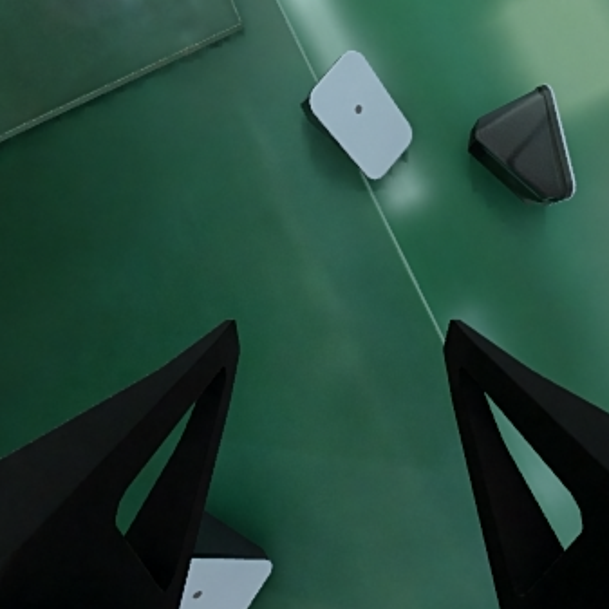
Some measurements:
Query: How wide is the charging dock at <347, 112> from the gripper's point of view? Tell me briefly.
Result: Close to 4.6 centimeters.
Query: How much does the charging dock at <347, 112> measure along its longest side? Tell me briefly.
Result: Roughly 7.0 centimeters at its longest.
